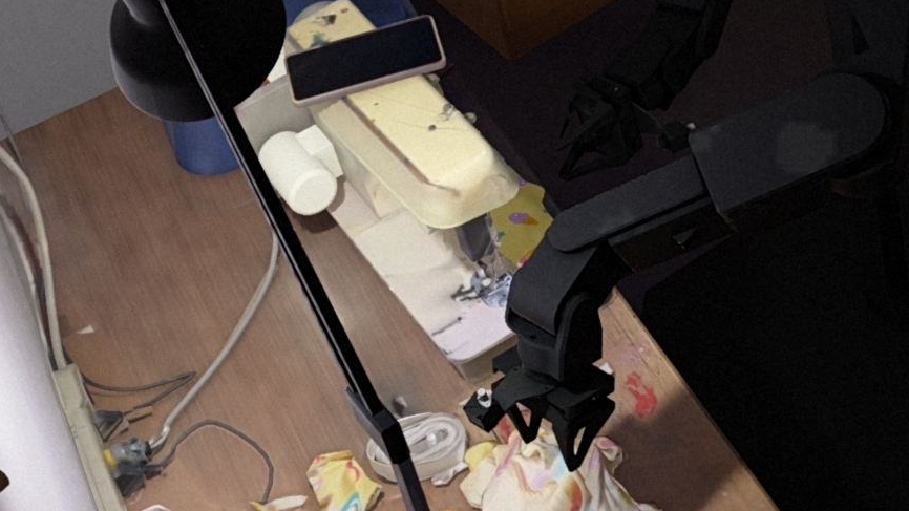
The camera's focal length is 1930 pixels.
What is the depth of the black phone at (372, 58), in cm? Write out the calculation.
Real size ~ 16.9 cm
Edges: (288, 83), (439, 39)
Size in pixels = sqrt((439 - 288)**2 + (83 - 39)**2) = 157 px
Depth = focal length * real size / size in pixels = 1930 * 16.9 / 157 = 207.8 cm
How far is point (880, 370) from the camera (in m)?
2.535
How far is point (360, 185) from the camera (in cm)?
221.3
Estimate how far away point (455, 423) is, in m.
2.022
